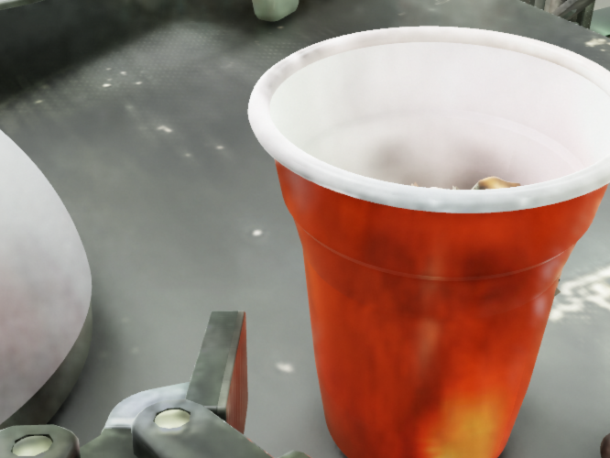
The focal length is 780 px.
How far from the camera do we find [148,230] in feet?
0.97

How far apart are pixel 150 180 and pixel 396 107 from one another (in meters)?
0.16

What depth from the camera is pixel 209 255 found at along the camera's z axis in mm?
281

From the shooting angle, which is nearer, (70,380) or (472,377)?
(472,377)

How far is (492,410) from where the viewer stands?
0.18m

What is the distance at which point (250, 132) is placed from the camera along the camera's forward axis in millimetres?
358

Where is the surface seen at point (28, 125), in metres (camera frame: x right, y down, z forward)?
(-0.129, -0.048, 0.368)

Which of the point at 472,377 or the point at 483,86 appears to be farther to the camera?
the point at 483,86

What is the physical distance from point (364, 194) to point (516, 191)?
0.03m

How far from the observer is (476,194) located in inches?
5.00

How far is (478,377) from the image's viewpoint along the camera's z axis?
0.17m

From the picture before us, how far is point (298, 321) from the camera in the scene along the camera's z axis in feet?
0.82

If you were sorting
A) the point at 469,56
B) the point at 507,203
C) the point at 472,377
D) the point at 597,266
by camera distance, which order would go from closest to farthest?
1. the point at 507,203
2. the point at 472,377
3. the point at 469,56
4. the point at 597,266

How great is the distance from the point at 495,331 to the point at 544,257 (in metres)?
0.02

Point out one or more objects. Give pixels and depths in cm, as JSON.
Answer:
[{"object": "red plastic cup", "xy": [453, 280], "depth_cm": 14.5}]

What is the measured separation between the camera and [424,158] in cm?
20.1

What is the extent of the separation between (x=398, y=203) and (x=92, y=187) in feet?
0.72

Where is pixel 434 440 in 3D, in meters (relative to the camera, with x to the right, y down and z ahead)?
(0.030, 0.049, 0.180)
